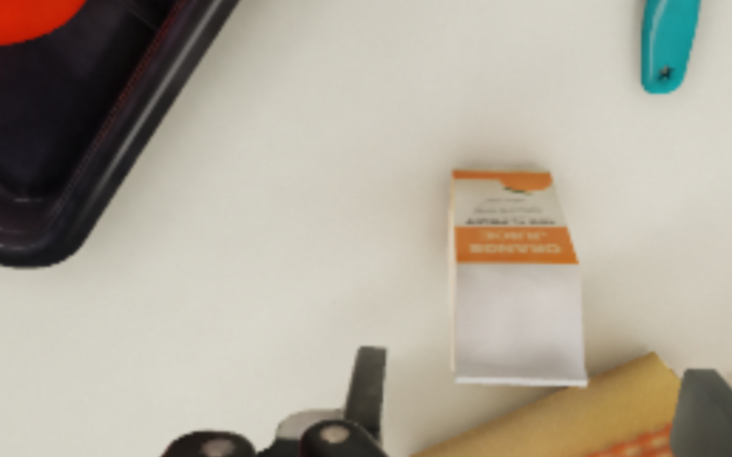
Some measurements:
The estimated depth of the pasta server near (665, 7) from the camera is 24.1 centimetres.
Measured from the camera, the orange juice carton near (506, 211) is 24.9 centimetres away.
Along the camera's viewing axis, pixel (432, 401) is 34.3 centimetres out.
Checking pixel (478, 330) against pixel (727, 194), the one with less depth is pixel (478, 330).
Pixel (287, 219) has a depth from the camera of 30.2 centimetres.
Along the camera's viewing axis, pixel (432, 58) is 26.6 centimetres out.
